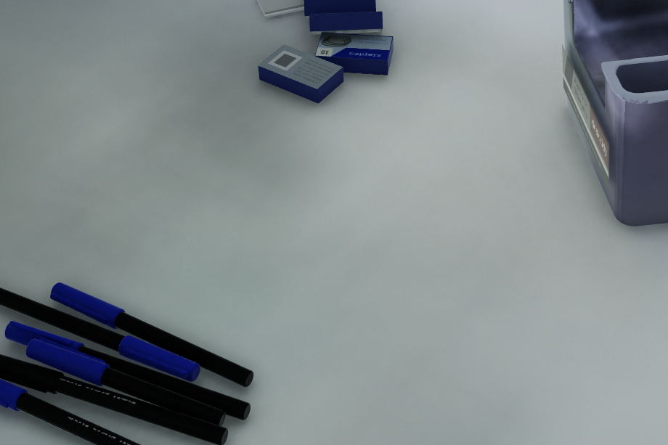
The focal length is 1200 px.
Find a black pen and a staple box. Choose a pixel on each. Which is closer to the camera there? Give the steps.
Black pen: at (152, 414), depth: about 60.6 cm
Staple box: at (337, 22), depth: about 83.0 cm
Depths: 60.6 < 83.0
Answer: black pen
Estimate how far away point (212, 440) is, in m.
0.596
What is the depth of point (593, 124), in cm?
69.8
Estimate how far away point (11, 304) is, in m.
0.671
